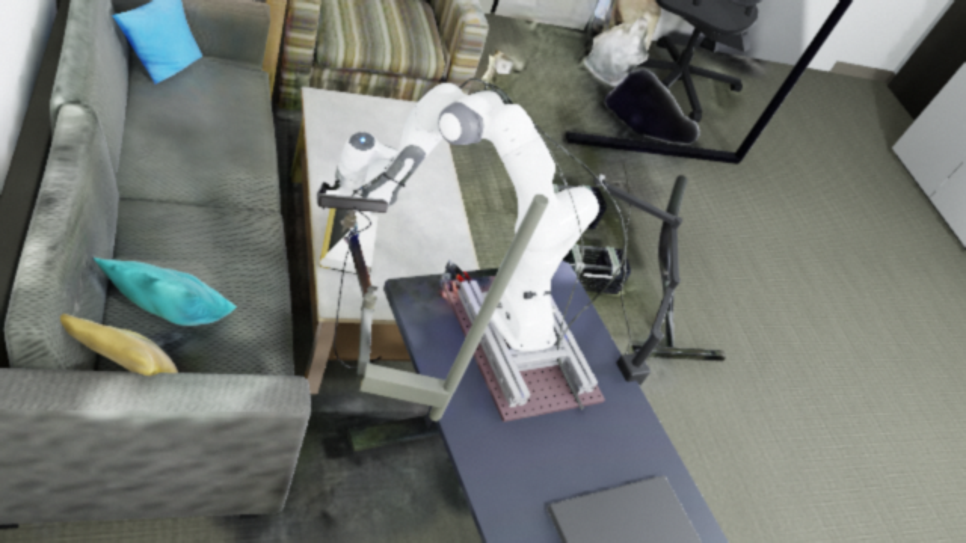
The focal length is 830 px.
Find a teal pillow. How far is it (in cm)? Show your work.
Location: (156, 288)
Opposite edges: (93, 258), (223, 317)
Apparent span = sqrt((223 - 93)**2 + (317 - 258)**2) = 143 px
Physical span ~ 36.1 cm
Distance = focal length * physical span / apparent span = 830 * 36.1 / 143 = 209.5 cm
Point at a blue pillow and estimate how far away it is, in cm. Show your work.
Location: (159, 33)
Opposite edges: (144, 4), (178, 72)
Apparent span = sqrt((178 - 144)**2 + (72 - 4)**2) = 76 px
Physical span ~ 25.3 cm
Distance = focal length * physical span / apparent span = 830 * 25.3 / 76 = 276.3 cm
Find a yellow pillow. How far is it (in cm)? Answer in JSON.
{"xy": [145, 350], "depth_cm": 195.6}
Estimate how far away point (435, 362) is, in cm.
213.1
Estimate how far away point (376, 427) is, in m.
2.73
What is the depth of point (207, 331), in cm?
234.3
